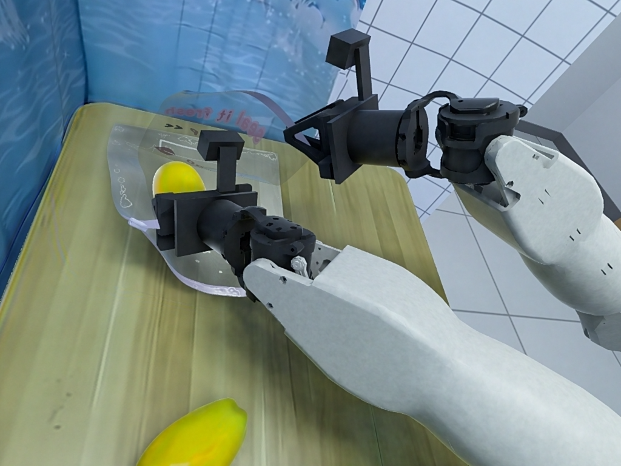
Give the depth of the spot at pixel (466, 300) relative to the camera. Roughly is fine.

approximately 1.74 meters

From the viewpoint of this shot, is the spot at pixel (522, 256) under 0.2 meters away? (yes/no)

no

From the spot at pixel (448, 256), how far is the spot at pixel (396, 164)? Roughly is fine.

approximately 1.61 meters

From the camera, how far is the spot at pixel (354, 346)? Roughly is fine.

approximately 0.31 meters

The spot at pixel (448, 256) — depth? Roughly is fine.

approximately 1.87 meters

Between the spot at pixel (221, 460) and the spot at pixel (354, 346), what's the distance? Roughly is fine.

approximately 0.16 meters

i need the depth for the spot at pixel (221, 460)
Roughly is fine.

approximately 0.34 meters

